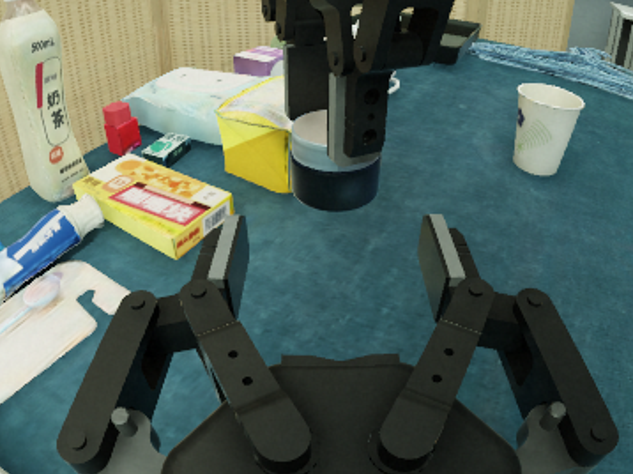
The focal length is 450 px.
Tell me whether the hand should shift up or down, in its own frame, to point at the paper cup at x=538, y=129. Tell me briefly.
It's down in the gripper's frame.

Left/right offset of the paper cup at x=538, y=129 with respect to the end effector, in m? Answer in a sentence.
The lateral offset of the paper cup at x=538, y=129 from the gripper fingertips is 0.218 metres to the right.

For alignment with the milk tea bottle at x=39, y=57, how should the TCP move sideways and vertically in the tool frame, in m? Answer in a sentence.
The in-plane displacement between the gripper axis and the milk tea bottle at x=39, y=57 amounts to 0.258 metres to the left and 0.025 metres up.

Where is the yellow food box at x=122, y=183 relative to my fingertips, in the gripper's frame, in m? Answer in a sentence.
Go 0.192 metres to the left, 0.100 metres down and 0.199 metres forward.

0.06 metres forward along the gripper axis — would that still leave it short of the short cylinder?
No

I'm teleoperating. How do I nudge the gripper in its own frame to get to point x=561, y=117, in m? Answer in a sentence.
It's 0.237 metres to the right, 0.051 metres down and 0.244 metres forward.

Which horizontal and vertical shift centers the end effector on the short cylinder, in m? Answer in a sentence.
The alignment correction needed for the short cylinder in the gripper frame is 0.011 metres to the right and 0.006 metres up.

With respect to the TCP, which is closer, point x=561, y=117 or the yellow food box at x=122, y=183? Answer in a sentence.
If you compare point x=561, y=117 and the yellow food box at x=122, y=183, the one nearest the gripper jaws is the yellow food box at x=122, y=183.

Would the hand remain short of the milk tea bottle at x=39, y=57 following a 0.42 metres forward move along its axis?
No

